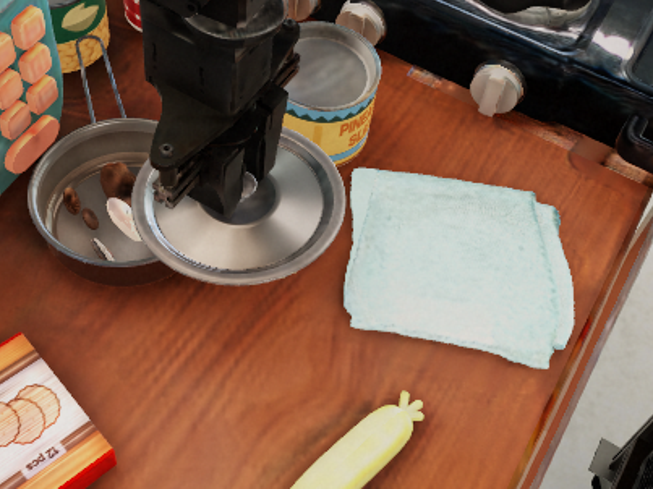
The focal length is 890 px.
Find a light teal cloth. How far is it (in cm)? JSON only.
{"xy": [412, 229], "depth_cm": 48.1}
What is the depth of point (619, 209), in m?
0.508
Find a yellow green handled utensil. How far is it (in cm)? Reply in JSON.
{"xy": [362, 452], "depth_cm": 38.5}
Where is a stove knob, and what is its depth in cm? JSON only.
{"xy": [506, 88], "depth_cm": 52.6}
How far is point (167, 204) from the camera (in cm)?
36.0
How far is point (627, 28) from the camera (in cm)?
54.1
